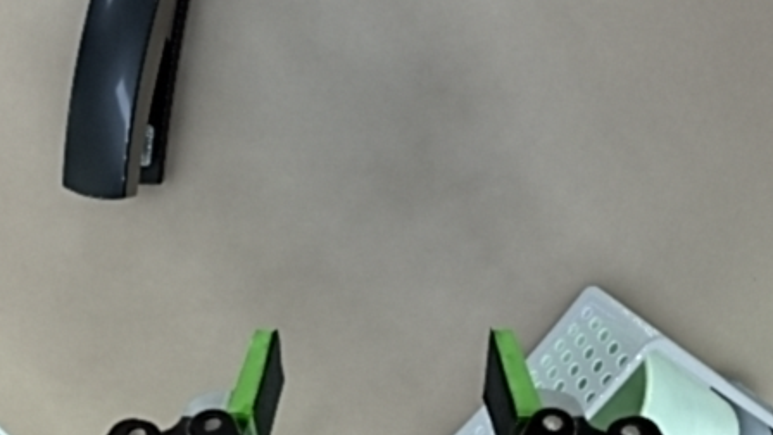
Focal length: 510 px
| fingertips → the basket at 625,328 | 139 millimeters |
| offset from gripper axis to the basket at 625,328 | right: 122 millimeters and down: 35 millimeters |
